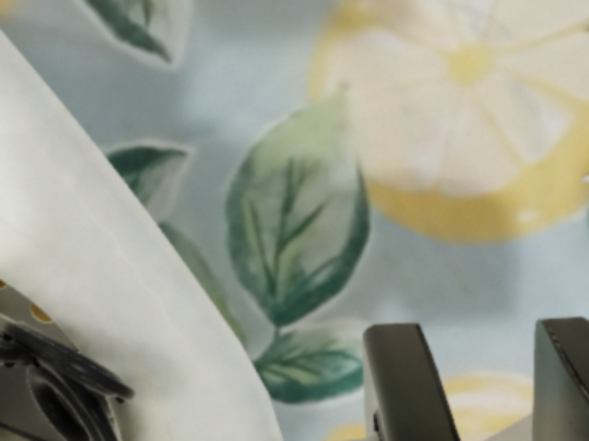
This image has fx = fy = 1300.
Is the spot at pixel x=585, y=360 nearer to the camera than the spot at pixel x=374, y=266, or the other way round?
spot at pixel x=585, y=360
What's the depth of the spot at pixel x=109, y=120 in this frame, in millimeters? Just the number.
306
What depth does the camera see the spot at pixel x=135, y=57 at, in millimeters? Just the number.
302
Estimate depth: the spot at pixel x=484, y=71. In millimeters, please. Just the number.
301
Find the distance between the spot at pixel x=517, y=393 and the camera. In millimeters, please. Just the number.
321
